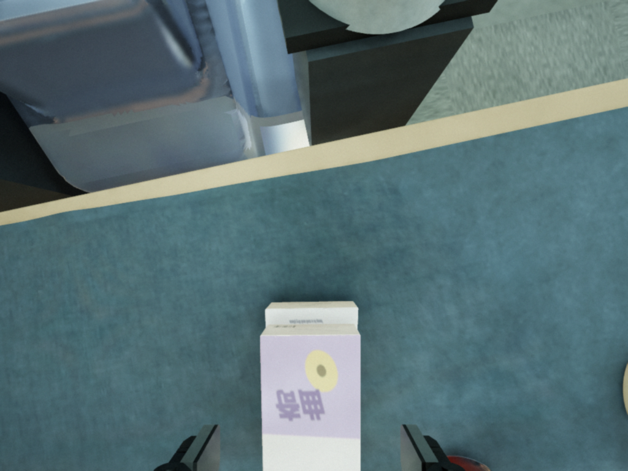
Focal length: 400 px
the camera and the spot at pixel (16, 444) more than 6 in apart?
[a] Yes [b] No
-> a
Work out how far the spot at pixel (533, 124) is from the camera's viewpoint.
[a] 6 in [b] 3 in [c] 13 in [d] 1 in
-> c
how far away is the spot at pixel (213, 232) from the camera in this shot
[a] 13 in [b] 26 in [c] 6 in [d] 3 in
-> a
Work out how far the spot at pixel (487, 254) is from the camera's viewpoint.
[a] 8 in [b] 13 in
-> b
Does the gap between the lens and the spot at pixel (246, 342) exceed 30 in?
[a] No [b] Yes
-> a
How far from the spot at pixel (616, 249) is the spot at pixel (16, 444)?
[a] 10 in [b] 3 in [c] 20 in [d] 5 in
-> c
